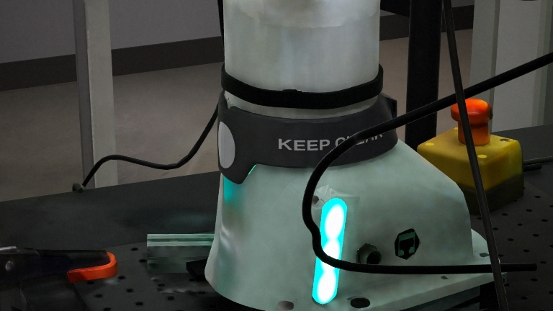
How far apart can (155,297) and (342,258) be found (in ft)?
0.572

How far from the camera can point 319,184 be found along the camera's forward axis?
907 mm

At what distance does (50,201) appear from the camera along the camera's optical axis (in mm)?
1230

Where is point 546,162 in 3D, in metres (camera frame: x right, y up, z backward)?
(0.274, -0.007, -1.333)

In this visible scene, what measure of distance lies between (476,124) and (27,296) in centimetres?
43.1

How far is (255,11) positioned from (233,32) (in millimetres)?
29

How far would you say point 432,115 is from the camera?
1.322 meters

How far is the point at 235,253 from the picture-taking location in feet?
3.095

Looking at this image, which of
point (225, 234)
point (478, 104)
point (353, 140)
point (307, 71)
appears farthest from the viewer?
point (478, 104)

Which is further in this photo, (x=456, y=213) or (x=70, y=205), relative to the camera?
(x=70, y=205)

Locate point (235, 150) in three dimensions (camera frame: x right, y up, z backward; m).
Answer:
(-0.029, 0.003, -0.922)

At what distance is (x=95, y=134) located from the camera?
106.33 inches

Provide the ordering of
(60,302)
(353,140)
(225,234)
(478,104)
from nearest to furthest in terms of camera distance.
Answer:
(353,140) < (225,234) < (60,302) < (478,104)

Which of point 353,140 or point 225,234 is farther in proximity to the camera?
point 225,234

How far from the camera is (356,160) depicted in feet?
2.997

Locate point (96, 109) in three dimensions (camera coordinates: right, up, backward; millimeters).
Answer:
(-369, 95, -2683)

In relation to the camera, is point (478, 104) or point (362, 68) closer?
point (362, 68)

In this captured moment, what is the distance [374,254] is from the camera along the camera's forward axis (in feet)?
3.037

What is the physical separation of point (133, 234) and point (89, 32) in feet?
4.994

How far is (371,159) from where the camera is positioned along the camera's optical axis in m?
0.926

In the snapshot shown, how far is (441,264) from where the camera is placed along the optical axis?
97.7cm

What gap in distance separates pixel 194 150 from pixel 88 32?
62.33 inches
